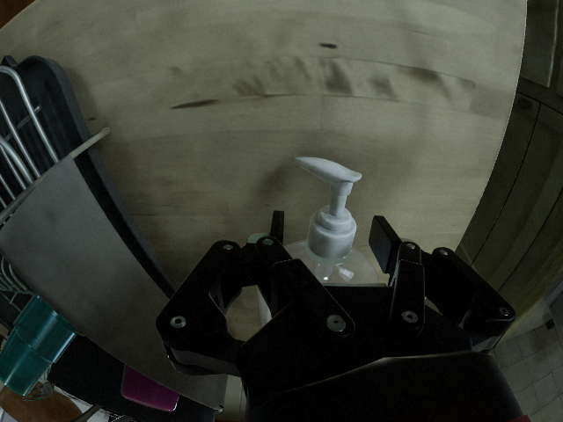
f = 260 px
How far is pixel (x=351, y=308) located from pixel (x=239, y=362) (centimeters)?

4.3 cm

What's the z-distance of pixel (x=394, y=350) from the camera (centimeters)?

6.6 cm, roughly.

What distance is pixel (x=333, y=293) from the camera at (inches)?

The camera is 3.6 in from pixel (x=333, y=293).

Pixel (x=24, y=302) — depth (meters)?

Its depth is about 0.235 m.

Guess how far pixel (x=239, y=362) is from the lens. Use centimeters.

Maybe 6.7 cm.

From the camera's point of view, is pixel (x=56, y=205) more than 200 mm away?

no

